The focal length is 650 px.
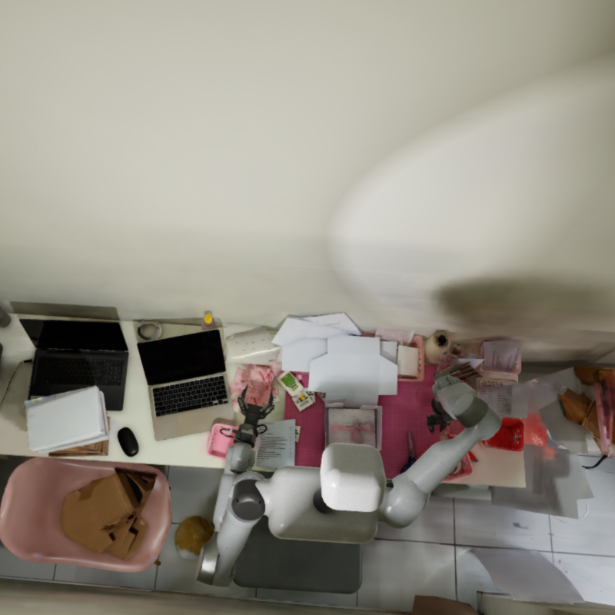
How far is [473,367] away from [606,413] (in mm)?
649

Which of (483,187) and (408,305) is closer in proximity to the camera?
(483,187)

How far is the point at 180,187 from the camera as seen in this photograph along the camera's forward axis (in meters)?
1.629

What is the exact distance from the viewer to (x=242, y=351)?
250.5 cm

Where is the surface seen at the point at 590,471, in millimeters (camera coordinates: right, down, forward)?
(1408, 817, 3304)

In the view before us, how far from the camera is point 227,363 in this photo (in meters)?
2.574

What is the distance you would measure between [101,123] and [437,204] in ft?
2.752

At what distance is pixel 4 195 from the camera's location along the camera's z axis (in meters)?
1.696

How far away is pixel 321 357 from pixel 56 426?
99.0 cm

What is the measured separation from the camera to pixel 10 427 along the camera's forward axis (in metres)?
2.418

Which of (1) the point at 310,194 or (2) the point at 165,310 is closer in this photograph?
(1) the point at 310,194

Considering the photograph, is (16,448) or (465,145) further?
(16,448)

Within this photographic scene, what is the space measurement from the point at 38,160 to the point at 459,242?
3.735 feet

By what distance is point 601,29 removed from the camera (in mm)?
1109

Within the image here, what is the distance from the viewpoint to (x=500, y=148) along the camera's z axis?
1.431m

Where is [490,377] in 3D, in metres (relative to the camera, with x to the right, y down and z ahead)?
(0.717, 0.275, 2.576)

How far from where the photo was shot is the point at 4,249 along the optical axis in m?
2.013
